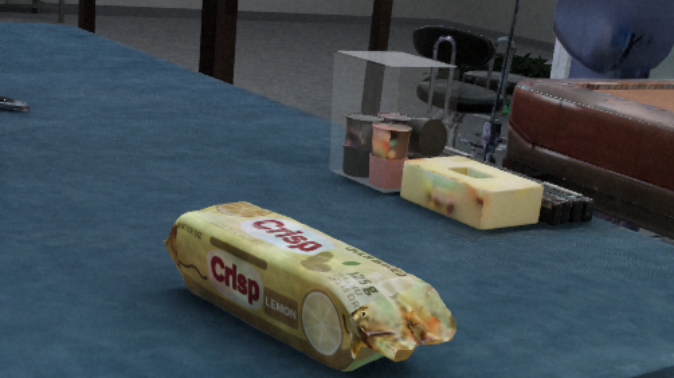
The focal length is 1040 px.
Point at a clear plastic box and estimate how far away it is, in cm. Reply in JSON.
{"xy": [371, 102], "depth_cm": 92.0}
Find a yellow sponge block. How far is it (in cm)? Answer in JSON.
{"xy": [477, 184], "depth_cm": 86.1}
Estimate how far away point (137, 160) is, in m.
0.94
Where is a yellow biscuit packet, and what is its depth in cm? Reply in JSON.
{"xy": [219, 249], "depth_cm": 60.4}
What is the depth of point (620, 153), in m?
1.52
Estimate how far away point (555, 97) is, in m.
1.61
